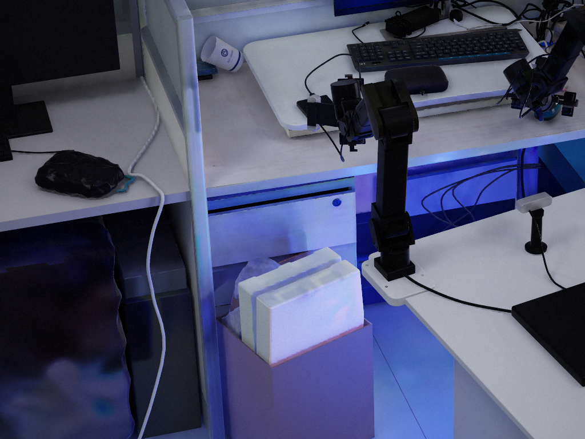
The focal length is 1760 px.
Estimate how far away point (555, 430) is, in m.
3.284
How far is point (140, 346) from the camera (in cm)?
432.6
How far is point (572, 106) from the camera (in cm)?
415.8
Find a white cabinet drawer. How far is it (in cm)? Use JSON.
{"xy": [327, 211], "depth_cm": 433.5}
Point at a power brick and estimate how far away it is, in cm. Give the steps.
Position in the image: (399, 26)
Opposite edges: (385, 27), (439, 16)
Size in the image = √((439 - 385)² + (27 - 16)²) = 55 px
Real size ≈ 14.9 cm
Depth = focal length × real size / size in the image = 1760 × 14.9 / 55 = 476.8 cm
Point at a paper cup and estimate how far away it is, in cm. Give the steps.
Position in the image: (225, 60)
Opposite edges: (203, 45), (241, 64)
Size in the image = √((241 - 203)² + (64 - 45)²) = 42 px
Real size ≈ 11.1 cm
Depth = focal length × real size / size in the image = 1760 × 11.1 / 42 = 465.1 cm
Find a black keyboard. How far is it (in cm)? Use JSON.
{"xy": [417, 56], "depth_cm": 440.3}
